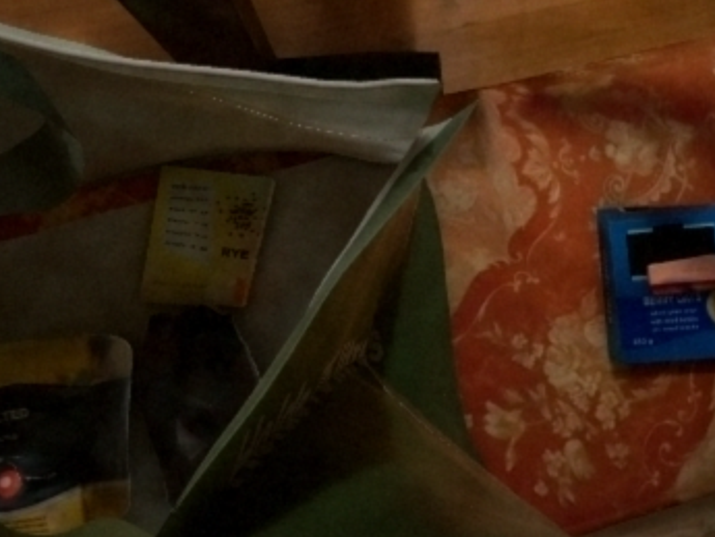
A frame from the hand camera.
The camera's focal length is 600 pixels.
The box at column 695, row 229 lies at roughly 52.3 centimeters from the camera.
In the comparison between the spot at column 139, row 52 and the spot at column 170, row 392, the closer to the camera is the spot at column 170, row 392.
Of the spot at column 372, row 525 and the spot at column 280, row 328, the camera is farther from the spot at column 280, row 328.
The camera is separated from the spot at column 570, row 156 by 56.0 centimeters.
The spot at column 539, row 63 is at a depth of 98.8 centimeters.
